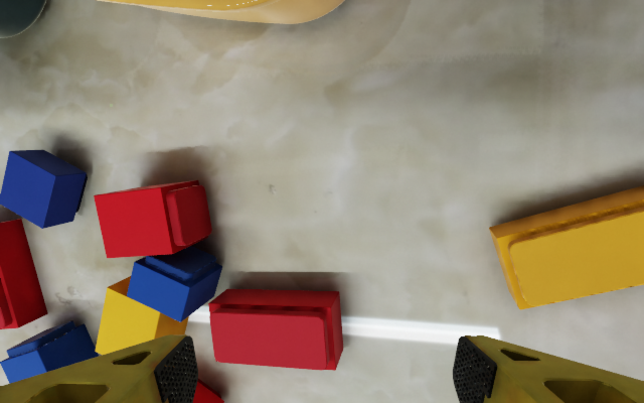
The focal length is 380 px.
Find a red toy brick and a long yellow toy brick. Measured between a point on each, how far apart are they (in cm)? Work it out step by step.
Red toy brick: at (256, 320), depth ≈ 18.3 cm
Long yellow toy brick: at (599, 258), depth ≈ 14.3 cm
Gap in the image plane ≈ 13.9 cm
Depth gap = 18.3 − 14.3 = 4.0 cm
Distance = √(gap in the image plane² + depth gap²) = √(13.9² + 4.0²) = 14.5 cm
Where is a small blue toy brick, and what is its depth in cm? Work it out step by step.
Pixel: (38, 202)
Edges: (25, 218), (56, 156)
Size in the image = √((56 − 25)² + (218 − 156)²) = 69 px
Actual size ≈ 3.7 cm
Depth = focal length × actual size / size in the image = 380 × 3.7 / 69 = 20.4 cm
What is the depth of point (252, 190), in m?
0.200
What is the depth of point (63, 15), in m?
0.211
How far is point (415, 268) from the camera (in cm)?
18.5
